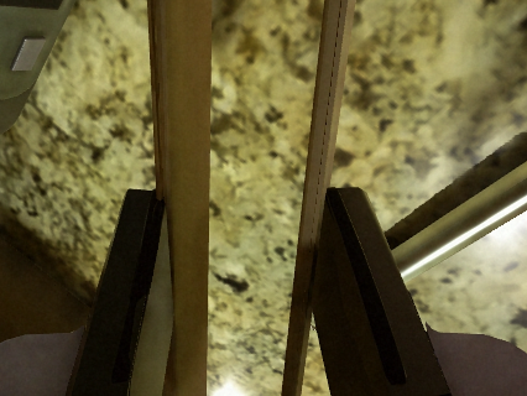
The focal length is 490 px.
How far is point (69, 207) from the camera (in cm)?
32.0
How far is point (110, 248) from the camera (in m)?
0.063
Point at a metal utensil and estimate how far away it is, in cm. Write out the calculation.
Position in the image: (496, 198)
Opposite edges: (460, 204), (481, 237)
Size in pixels = √((481 − 460)² + (237 − 204)²) = 39 px
True size ≈ 1.7 cm
Distance from the camera = focal length × true size / size in pixels = 490 × 1.7 / 39 = 21.4 cm
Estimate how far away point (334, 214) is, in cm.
6.8
